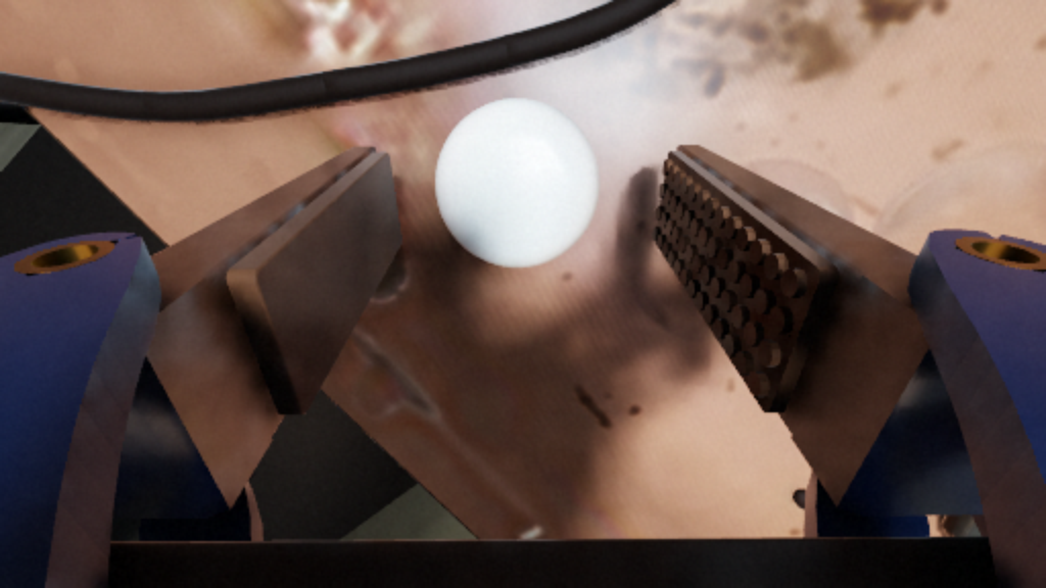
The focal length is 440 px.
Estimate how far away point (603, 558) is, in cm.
1.9
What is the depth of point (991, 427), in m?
0.022
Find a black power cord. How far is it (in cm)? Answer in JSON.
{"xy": [595, 21], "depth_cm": 9.7}
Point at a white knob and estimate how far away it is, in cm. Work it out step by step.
Pixel: (499, 170)
Edges: (517, 98), (517, 267)
Size in pixels = 267 - 98 = 169 px
Actual size ≈ 3.6 cm
Depth = focal length * actual size / size in pixels = 440 * 3.6 / 169 = 9.4 cm
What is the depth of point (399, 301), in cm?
12.1
